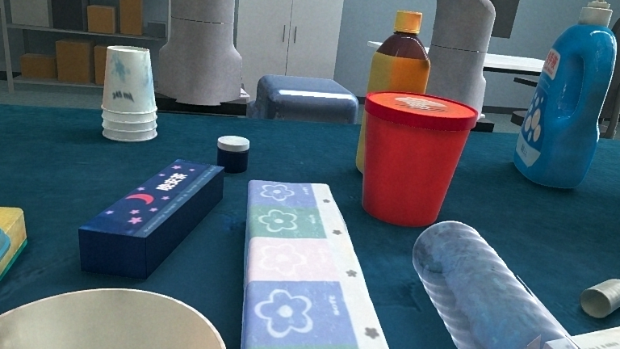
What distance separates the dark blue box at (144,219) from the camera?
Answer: approximately 13.9 inches
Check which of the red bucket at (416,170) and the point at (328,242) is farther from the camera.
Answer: the red bucket at (416,170)
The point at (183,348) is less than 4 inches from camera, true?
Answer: no
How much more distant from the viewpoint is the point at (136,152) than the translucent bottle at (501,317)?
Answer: approximately 13.1 inches
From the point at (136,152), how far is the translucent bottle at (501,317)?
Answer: approximately 19.1 inches
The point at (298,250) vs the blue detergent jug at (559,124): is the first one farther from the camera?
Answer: no
